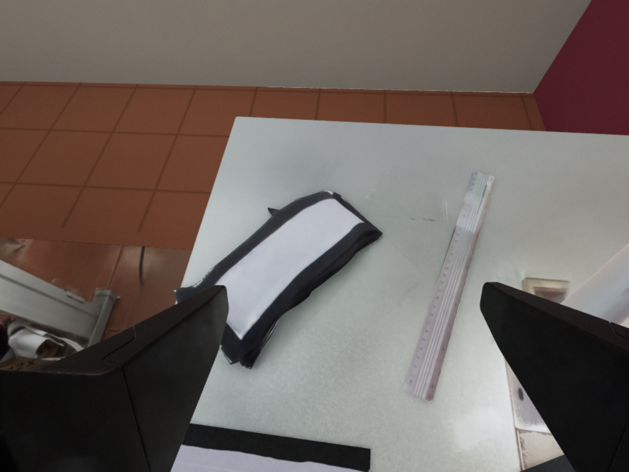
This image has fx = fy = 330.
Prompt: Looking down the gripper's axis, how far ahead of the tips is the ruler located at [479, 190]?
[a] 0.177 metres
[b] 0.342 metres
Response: b

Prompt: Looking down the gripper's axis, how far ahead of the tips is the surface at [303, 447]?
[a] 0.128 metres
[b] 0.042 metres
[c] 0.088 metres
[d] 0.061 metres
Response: a

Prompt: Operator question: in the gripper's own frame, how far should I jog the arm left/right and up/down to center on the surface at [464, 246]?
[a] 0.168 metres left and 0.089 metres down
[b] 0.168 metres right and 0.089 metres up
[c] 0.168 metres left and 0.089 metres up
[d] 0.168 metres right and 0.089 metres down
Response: d

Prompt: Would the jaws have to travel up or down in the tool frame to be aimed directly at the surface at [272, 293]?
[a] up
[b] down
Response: b

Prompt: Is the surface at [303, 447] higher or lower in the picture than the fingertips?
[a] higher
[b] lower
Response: b

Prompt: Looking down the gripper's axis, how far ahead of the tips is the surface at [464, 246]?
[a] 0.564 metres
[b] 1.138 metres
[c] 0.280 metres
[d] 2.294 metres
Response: c

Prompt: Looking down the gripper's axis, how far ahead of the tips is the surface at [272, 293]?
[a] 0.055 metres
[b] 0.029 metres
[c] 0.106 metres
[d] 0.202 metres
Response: d

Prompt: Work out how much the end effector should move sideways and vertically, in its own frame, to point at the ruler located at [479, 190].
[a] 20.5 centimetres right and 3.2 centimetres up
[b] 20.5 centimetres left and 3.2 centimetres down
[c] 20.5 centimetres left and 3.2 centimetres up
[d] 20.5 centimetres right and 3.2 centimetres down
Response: d

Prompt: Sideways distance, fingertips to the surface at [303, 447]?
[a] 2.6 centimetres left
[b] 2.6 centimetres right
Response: a

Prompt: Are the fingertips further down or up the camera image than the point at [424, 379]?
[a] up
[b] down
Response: a

